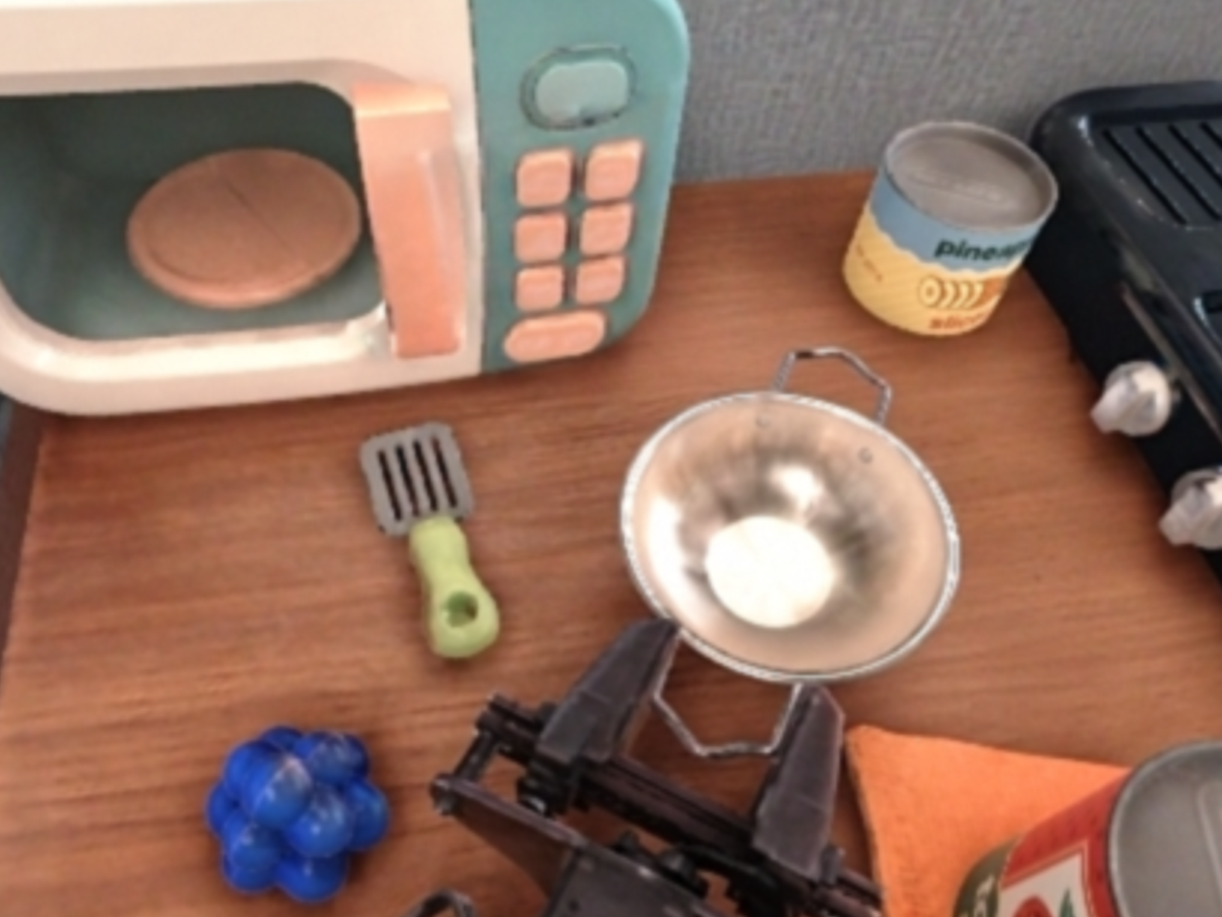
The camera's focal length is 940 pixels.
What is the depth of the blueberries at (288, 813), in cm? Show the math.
Real size ~ 4.7 cm
Opposite edges: (206, 813), (387, 813)
Apparent size = 387 - 206 = 181 px
Distance = focal length * real size / apparent size = 940 * 4.7 / 181 = 24.4 cm
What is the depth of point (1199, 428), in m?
0.321
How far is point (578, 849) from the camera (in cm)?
19.9
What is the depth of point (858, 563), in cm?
29.3
